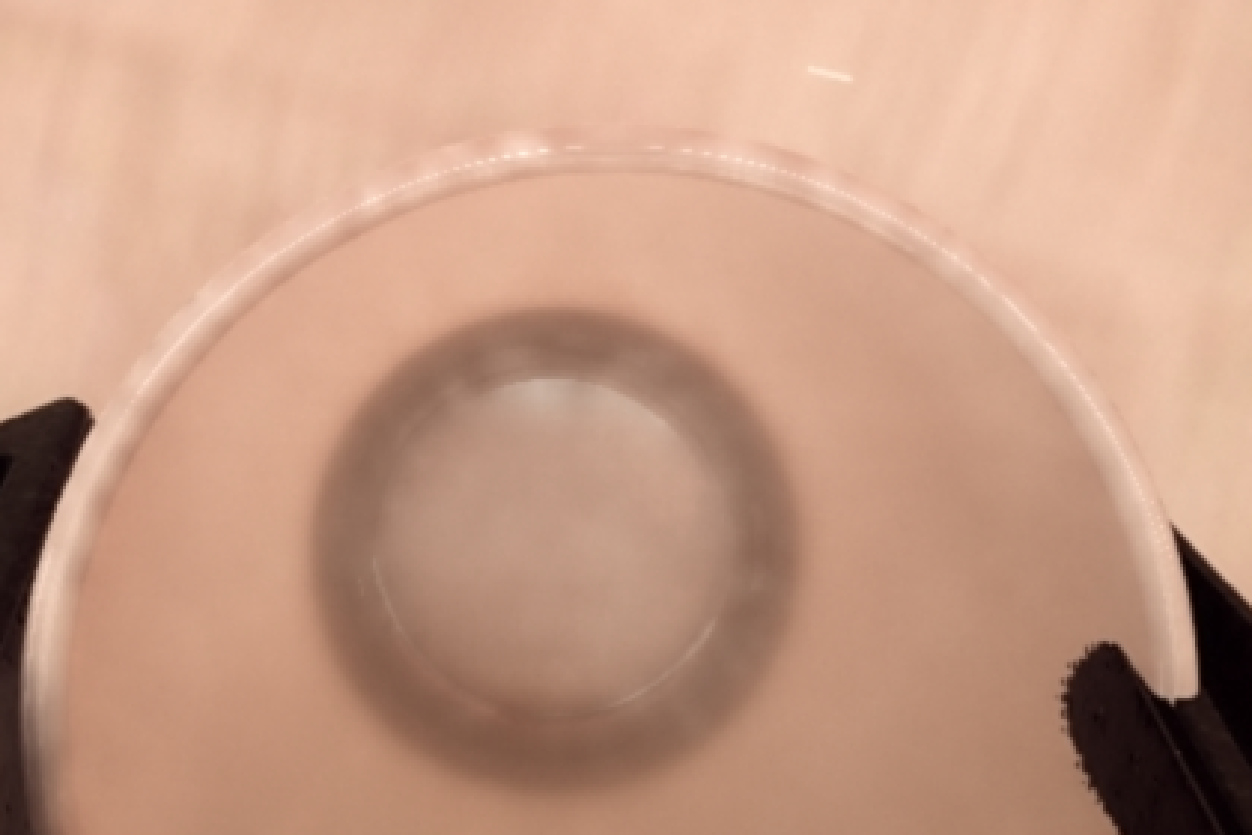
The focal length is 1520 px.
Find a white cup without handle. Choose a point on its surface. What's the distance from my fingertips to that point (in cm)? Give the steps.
Where the fingertips would meet: pixel (580, 499), depth ≈ 12.7 cm
White cup without handle: pixel (433, 818), depth ≈ 16.4 cm
Forward = object depth − fingertip depth = 16.4 − 12.7 = 3.7 cm
Right of the fingertips ≈ -1.5 cm
Down from the fingertips ≈ 3.6 cm
Straight-line distance = √(forward² + right² + down²) = √(3.7² + (-1.5)² + 3.6²) = 5.4 cm
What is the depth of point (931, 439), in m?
0.123
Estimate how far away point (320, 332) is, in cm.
11.9
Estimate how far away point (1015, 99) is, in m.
0.218
